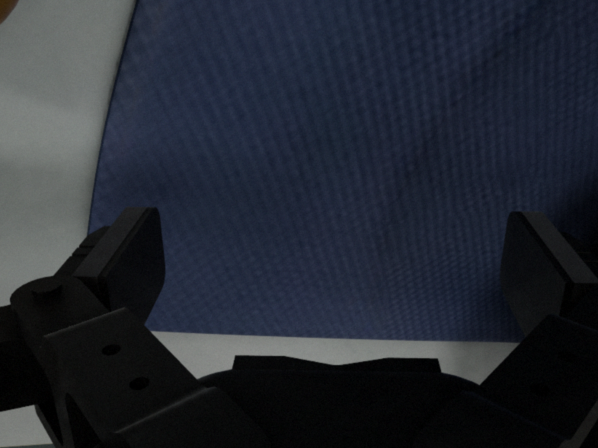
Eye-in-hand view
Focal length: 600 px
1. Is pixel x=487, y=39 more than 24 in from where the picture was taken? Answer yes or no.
No.
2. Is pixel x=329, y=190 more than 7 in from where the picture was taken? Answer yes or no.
Yes.
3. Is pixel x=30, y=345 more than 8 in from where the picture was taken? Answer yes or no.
No.
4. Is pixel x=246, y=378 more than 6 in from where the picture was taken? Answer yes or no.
No.
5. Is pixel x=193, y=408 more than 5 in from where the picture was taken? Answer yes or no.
No.
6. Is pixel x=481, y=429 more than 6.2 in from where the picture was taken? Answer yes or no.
No.
